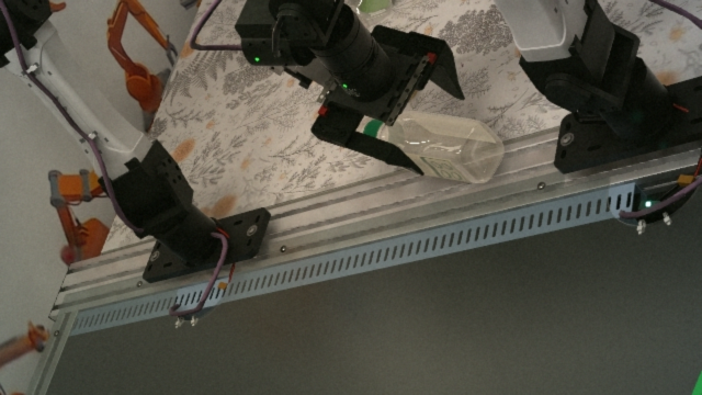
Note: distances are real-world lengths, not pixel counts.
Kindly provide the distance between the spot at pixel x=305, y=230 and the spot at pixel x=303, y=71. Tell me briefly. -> Approximately 23 centimetres.
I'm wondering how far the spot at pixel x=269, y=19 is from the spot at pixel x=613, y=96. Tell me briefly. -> About 35 centimetres apart.
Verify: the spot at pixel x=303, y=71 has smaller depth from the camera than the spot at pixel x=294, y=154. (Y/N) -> Y
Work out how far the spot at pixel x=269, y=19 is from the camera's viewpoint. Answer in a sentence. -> It's 128 centimetres away.
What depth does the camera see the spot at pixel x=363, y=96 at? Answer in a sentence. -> The camera is 133 centimetres from the spot at pixel x=363, y=96.
